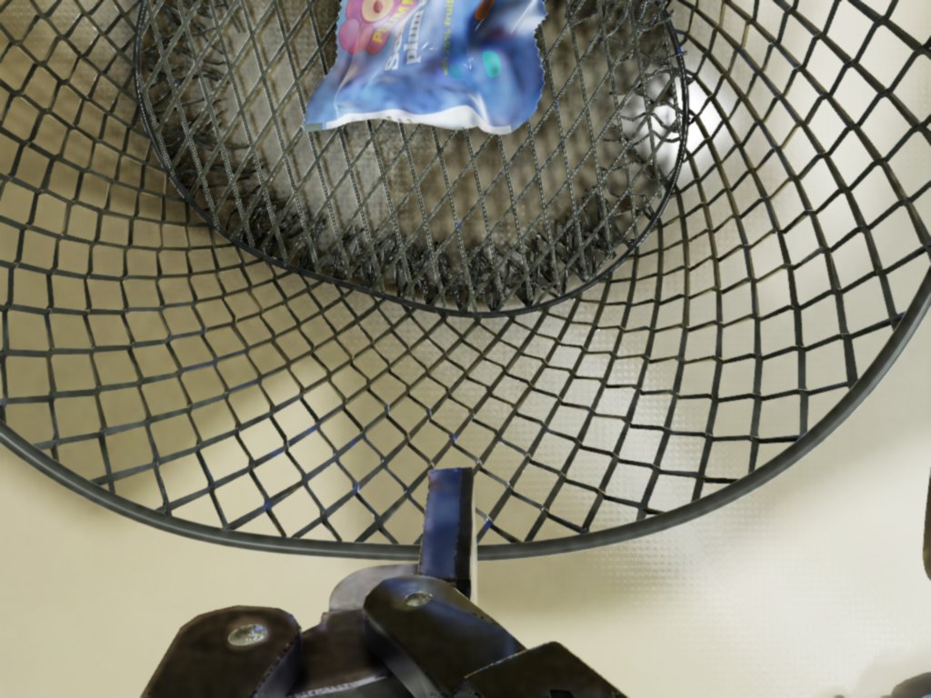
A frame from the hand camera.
Q: In this wrist-cam shot, is the spot at pixel column 75, row 246 on the left or the right side of the fingers?
A: Left
Q: Is the separation between the black mesh basket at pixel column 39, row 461 and the tool tip below 6 cm? Yes or no?
A: No
Q: Which direction, up or down in its own view, must the hand go to point right at the spot at pixel column 75, row 246?
A: Up
